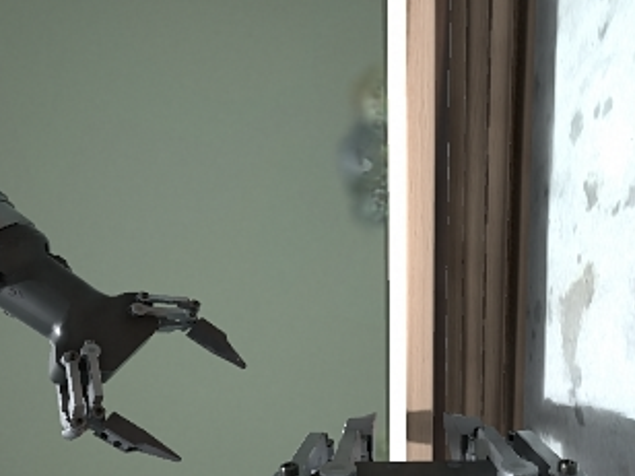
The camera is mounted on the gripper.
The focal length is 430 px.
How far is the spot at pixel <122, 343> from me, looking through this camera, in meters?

The depth is 0.353 meters.

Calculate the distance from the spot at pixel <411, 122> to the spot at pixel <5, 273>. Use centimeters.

About 29.0 centimeters, straight-line.

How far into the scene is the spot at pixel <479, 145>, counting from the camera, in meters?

I'd estimate 0.283 meters.

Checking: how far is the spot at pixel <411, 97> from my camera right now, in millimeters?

Depth: 221 millimeters.

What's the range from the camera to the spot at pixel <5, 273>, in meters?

I'd estimate 0.335 meters.

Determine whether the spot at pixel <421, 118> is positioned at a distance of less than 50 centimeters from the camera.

yes

